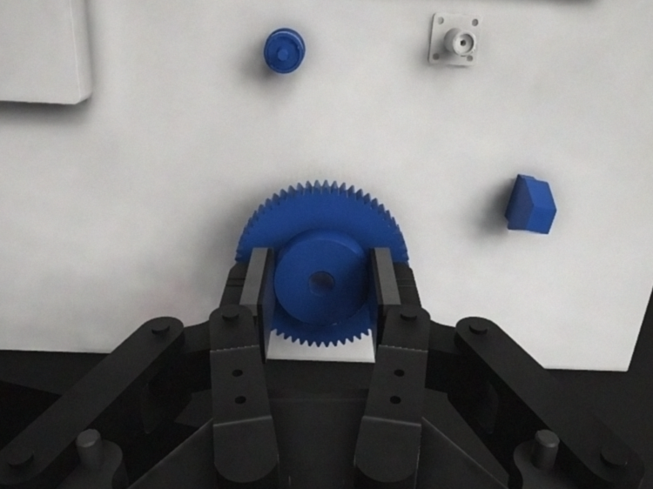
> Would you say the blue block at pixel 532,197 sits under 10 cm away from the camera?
no
